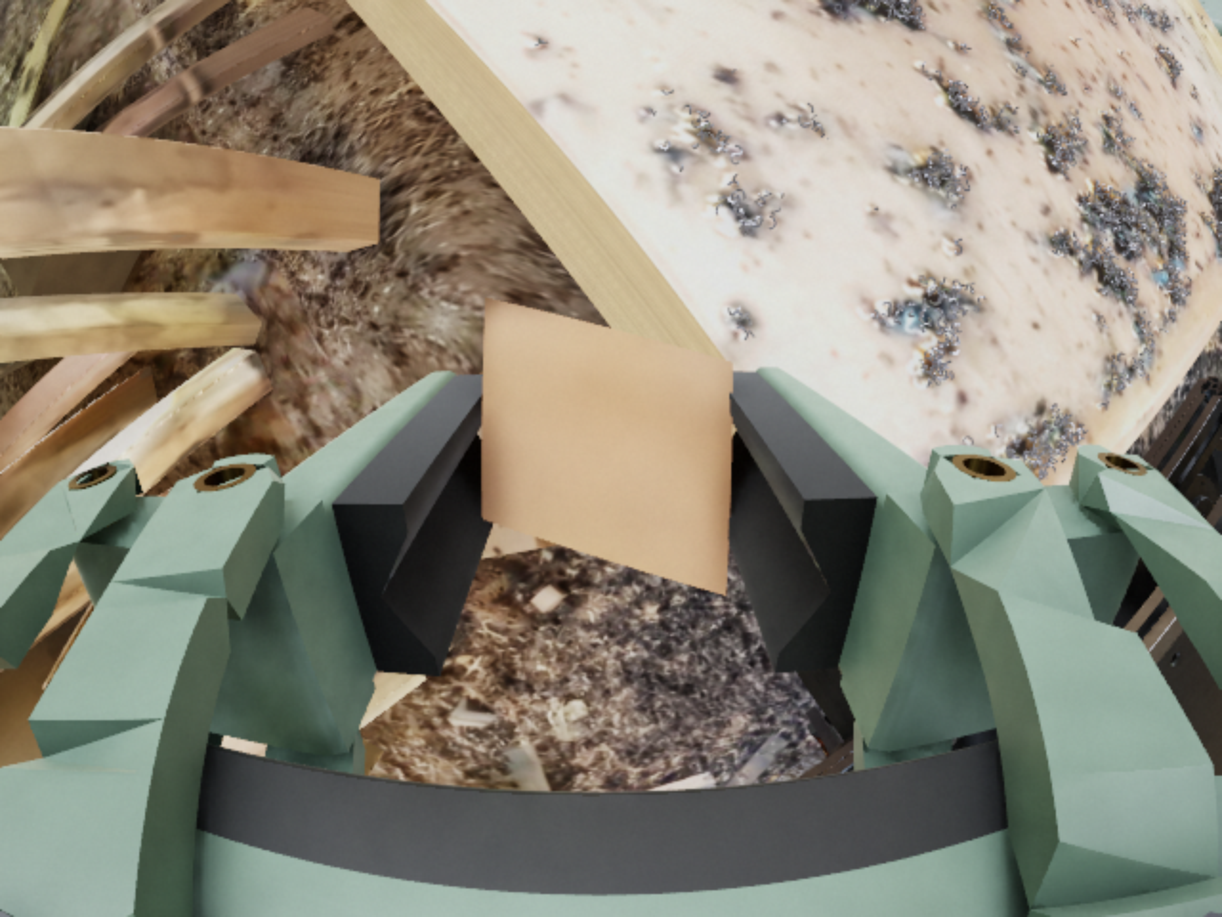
How much jaw opening does the small tan wood block @ (634, 474) require, in mm? Number only. 38
